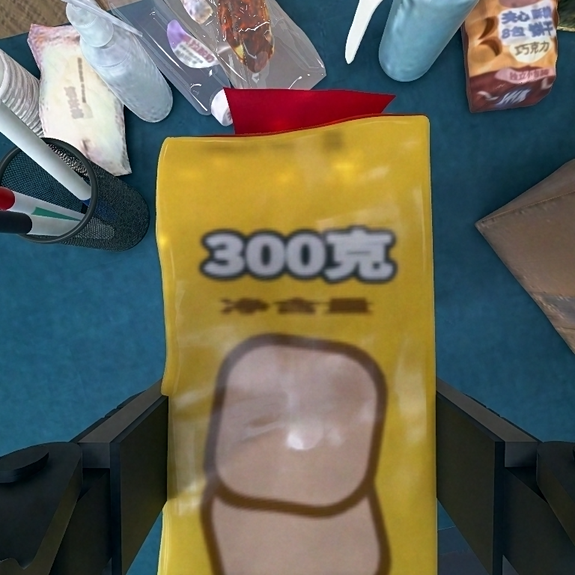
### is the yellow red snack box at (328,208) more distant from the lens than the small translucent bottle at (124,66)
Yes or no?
No

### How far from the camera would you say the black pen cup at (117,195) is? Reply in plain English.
It's about 26.7 centimetres away.

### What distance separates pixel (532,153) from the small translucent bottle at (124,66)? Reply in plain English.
That's roughly 44.2 centimetres.

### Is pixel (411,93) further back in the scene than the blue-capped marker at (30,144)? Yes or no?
Yes

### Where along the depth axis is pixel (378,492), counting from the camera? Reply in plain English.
I'd estimate 6.1 centimetres.

